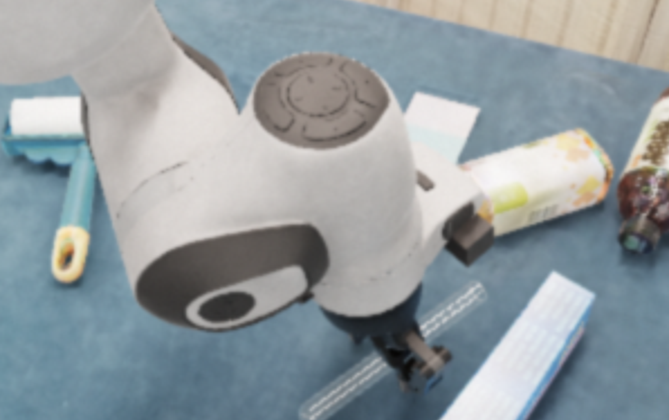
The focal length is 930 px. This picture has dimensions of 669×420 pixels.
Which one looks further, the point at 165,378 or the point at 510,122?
the point at 510,122

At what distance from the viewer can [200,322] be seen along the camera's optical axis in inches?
20.40

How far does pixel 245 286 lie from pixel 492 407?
0.28 m

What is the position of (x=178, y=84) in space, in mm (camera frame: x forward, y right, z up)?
(542, -92, 75)

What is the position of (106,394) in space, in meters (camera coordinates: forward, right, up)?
(0.756, -0.188, -0.152)

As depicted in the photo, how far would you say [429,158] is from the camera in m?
0.63

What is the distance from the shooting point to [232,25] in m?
1.07

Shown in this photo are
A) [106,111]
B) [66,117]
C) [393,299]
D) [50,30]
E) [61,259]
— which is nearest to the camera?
[50,30]

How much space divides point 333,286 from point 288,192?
0.359 ft

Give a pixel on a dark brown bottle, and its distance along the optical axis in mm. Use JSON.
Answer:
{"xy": [663, 198], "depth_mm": 835}

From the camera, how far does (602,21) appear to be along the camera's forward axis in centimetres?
121.8

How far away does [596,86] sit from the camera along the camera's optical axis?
1.01 metres

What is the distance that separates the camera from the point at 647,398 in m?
0.77

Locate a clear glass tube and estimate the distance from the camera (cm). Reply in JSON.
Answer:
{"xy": [346, 387], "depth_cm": 74.6}

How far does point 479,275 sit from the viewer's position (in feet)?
2.78

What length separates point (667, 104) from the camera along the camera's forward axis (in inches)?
35.85

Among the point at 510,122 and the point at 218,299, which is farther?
the point at 510,122

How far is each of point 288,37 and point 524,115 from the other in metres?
0.28

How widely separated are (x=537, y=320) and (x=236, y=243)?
34.5 cm

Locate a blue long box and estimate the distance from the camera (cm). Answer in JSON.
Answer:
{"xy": [551, 313], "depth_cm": 75.7}
